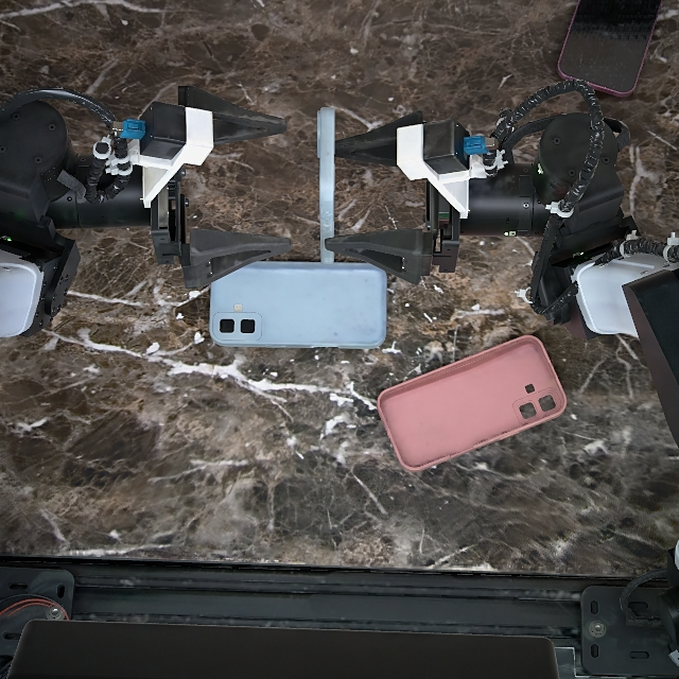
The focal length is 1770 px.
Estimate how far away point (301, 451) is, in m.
1.481
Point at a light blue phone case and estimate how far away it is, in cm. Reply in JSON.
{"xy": [323, 151], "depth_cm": 128.3}
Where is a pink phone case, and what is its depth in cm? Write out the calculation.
Pixel: (447, 416)
Edges: (388, 436), (554, 370)
Size in the image = √((554 − 388)² + (436 − 370)²) = 179 px
True size ≈ 15.1 cm
Distance from the camera = focal length × true size / size in the image = 1770 × 15.1 / 179 = 149.3 cm
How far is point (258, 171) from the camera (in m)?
1.552
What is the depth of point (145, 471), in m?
1.476
